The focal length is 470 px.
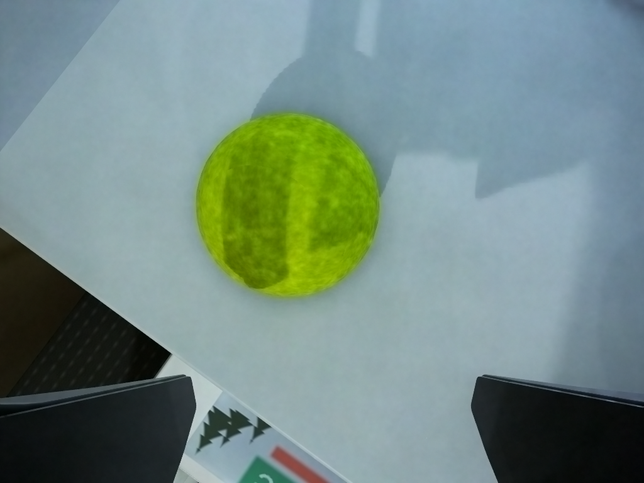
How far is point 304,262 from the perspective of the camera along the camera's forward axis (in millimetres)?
146

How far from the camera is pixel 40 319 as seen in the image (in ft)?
2.804

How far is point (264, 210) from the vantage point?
0.456 ft

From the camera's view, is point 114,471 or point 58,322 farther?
point 58,322

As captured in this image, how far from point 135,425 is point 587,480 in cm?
7.6

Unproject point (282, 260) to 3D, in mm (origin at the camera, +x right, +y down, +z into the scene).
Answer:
(-12, 6, 144)

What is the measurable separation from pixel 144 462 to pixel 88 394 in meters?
0.027

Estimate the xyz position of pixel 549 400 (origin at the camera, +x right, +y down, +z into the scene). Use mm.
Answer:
(40, 28, 83)

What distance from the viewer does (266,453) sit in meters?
0.354

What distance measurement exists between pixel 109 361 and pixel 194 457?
700 millimetres

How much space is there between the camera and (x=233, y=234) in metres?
0.144

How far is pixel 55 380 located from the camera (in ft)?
3.141

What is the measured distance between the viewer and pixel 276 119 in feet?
0.500

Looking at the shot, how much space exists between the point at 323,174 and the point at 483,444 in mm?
84

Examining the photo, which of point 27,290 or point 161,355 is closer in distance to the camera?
point 27,290

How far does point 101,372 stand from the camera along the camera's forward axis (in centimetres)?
95.9

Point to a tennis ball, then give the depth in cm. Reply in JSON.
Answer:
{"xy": [253, 211], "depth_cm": 14.0}

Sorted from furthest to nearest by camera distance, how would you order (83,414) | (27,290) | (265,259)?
(27,290) → (265,259) → (83,414)
